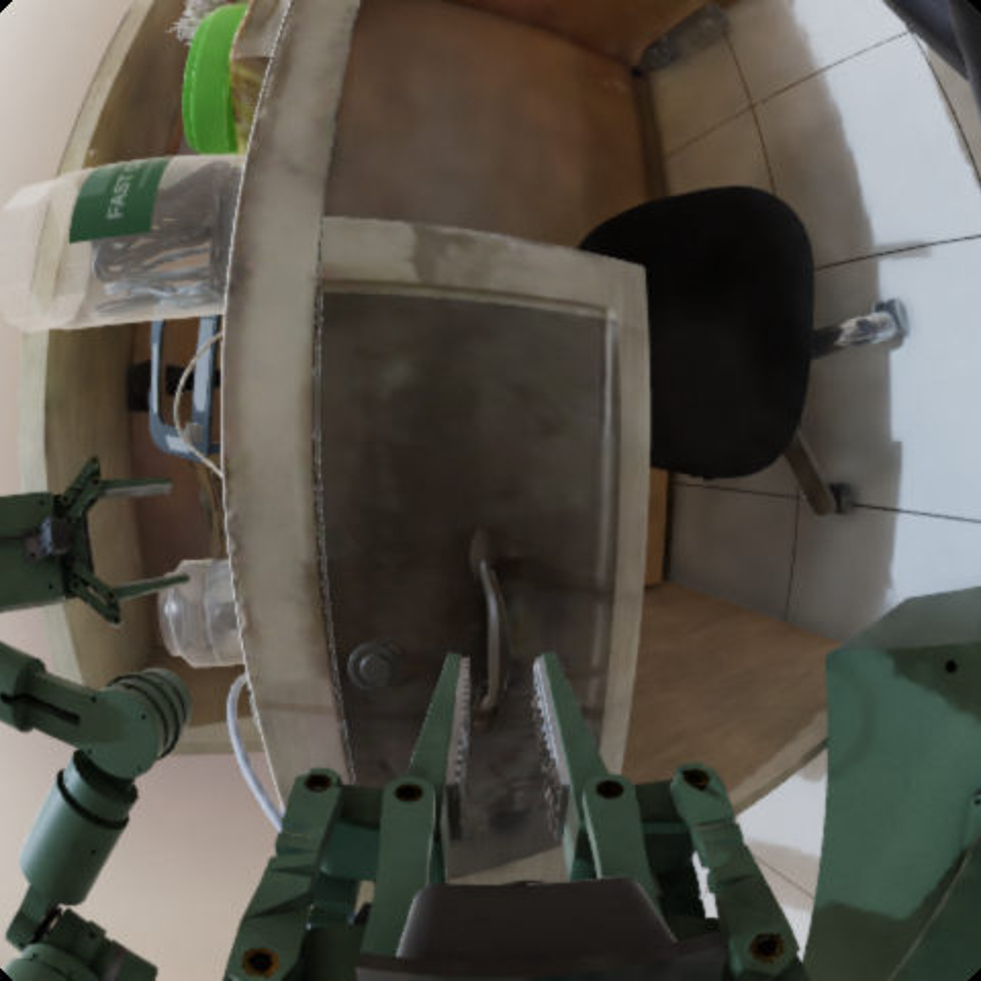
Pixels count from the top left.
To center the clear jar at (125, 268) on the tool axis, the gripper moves 17.5 centimetres left and 17.3 centimetres up.
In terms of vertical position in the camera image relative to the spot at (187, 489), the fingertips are further down.
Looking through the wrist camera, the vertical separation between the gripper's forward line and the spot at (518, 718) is 5.5 centimetres down.
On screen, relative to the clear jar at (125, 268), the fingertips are lower.
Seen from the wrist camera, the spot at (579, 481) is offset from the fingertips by 3.8 centimetres right.
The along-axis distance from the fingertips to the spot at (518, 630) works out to 5.8 centimetres.
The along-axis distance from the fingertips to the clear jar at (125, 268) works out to 2.1 centimetres.
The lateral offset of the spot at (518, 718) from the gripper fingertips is 1.0 centimetres right.
